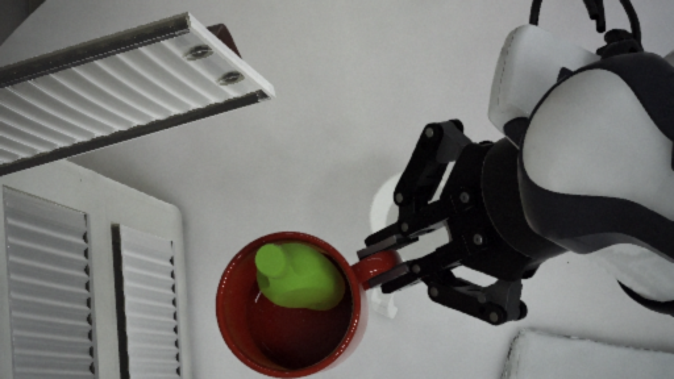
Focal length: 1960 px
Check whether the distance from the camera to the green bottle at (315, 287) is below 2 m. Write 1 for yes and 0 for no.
1

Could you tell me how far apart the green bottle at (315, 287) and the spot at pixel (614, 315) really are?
~0.54 m

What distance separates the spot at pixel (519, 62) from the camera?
~1.04 m

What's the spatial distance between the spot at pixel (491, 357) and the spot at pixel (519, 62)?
~0.65 m

